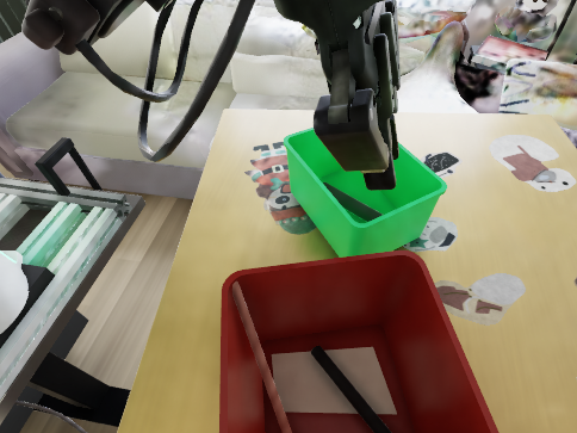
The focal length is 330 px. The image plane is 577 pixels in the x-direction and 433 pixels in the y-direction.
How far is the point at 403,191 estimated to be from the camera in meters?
0.354

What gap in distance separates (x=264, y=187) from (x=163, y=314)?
0.591 feet

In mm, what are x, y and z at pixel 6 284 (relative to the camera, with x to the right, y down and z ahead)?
(-377, 93, 480)

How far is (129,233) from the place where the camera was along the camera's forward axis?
63.43 inches

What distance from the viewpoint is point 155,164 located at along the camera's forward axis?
153.9 centimetres

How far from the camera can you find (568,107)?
39.75 inches

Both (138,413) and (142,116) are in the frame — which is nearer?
(142,116)

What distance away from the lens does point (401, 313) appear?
24.9 cm

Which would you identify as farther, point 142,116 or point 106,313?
point 106,313

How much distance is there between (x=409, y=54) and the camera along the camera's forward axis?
4.500 ft

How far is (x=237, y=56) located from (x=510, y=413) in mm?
1565

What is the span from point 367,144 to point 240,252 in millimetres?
217

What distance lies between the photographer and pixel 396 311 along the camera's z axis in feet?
0.845

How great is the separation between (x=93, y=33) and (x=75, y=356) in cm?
141.6

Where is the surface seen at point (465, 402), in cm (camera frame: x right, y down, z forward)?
(9.7, 10.2, 17.2)

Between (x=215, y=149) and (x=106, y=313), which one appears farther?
(x=106, y=313)

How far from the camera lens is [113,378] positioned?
1.178 meters
